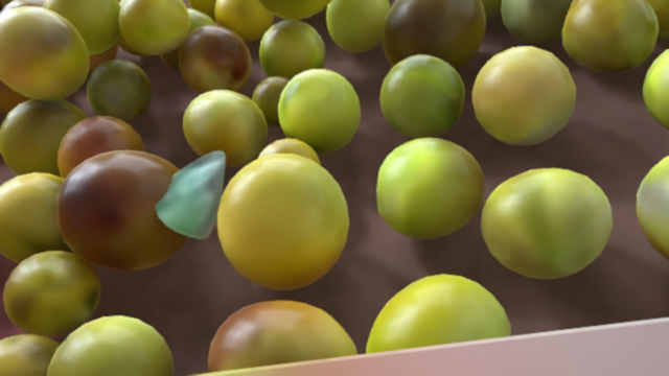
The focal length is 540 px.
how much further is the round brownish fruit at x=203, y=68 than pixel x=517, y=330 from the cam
92 millimeters.
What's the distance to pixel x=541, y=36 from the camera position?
233 millimeters.
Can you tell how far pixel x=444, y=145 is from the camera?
170 millimeters.
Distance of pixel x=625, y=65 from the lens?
207 millimeters.
